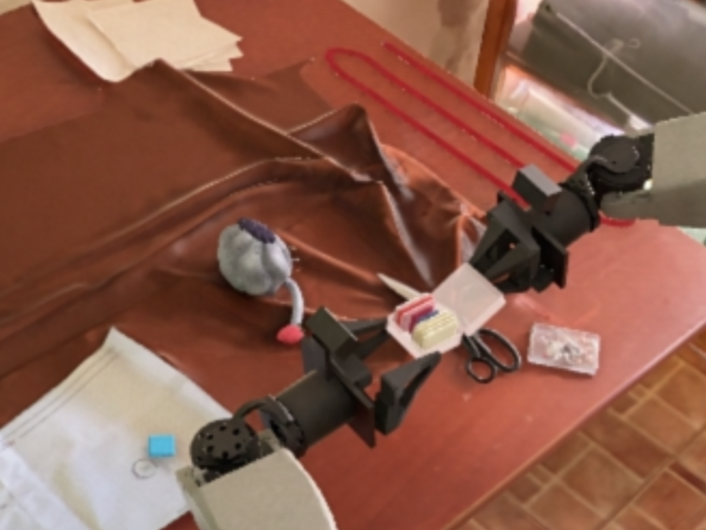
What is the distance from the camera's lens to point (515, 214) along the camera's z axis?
139.1cm

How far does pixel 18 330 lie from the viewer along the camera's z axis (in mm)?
1505

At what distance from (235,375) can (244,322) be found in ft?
0.266

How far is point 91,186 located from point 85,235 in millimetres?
90

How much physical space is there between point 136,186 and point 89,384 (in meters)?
0.329

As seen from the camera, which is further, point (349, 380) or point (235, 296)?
point (235, 296)

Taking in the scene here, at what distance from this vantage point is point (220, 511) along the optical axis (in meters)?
1.115

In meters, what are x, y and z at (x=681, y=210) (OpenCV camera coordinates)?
(0.336, -0.056, 1.397)

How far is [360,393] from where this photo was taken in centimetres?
122.0

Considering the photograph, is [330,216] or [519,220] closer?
[519,220]

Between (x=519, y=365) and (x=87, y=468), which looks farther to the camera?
(x=519, y=365)

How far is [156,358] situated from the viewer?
1.468 meters

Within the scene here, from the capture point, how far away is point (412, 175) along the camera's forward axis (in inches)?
69.42

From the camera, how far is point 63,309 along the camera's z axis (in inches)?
60.29

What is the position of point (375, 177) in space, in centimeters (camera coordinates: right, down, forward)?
(2.9, -11.1, 173.9)

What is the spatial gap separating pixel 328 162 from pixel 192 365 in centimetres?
35.7

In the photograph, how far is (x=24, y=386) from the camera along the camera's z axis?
1.454m

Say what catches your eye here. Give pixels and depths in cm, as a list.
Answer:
- clear pin box (552, 352): 154.7 cm
- translucent plastic box (455, 296): 132.6 cm
- black handled scissors (472, 347): 154.5 cm
- grey pincushion (246, 250): 153.5 cm
